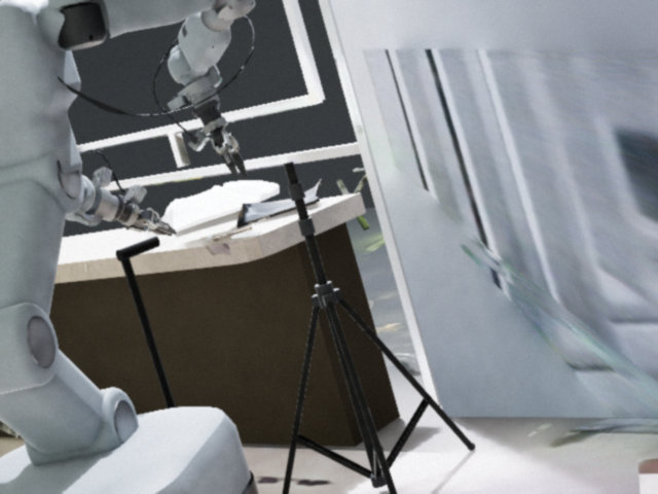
The distance between the camera and the white animal mask seen at (209, 204) comes out to 3.3 meters.
The black cylindrical bar seen at (149, 243) and the black tripod stand seen at (328, 301) sit about 0.5 meters from each other.
The Euclidean distance from the point at (529, 117) to the point at (374, 337) measures 0.6 meters.
The black cylindrical bar seen at (149, 243) sits 2.9 meters from the camera.
